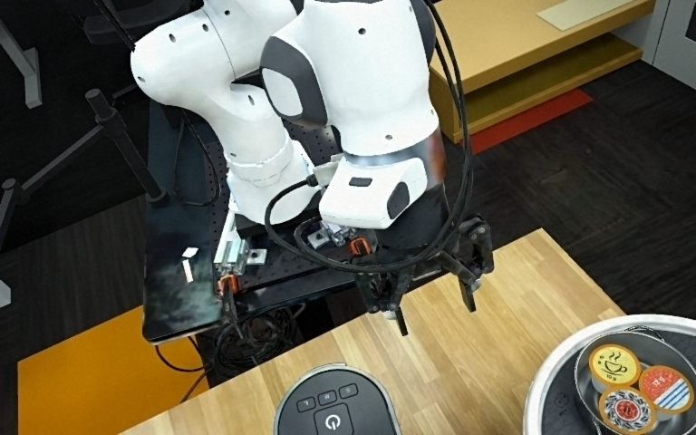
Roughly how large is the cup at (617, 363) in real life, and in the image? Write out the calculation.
Real span ≈ 5.2 cm
Opposite edges: (591, 372), (637, 358)
Span in the image = √((637 − 591)² + (372 − 358)²) = 48 px
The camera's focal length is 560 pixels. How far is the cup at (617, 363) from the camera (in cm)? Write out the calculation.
Distance = focal length × real span / span in the image = 560 × 5.2 / 48 = 60.7 cm
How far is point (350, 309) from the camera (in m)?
1.853
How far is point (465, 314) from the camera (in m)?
0.935
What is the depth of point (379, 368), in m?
0.899
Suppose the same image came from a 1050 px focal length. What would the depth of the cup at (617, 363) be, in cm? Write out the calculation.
Distance = focal length × real span / span in the image = 1050 × 5.2 / 48 = 113.8 cm
